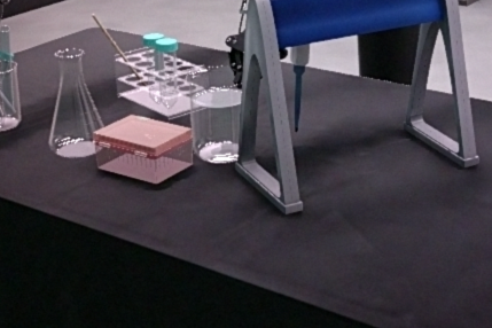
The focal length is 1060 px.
Operator: Tell me how far into the scene the pink box at (137,137) sits, measured from the camera.
A: 0.37 m B: 0.73 m C: 1.45 m
Robot: C
Operator: Estimate the physical length of the pink box at (137,137) from the picture.
A: 0.05 m B: 0.07 m C: 0.10 m D: 0.14 m
Robot: D
Operator: depth of the clear glass test tube at (4,39)
A: 0.75 m B: 1.57 m C: 0.17 m D: 0.36 m
Robot: B
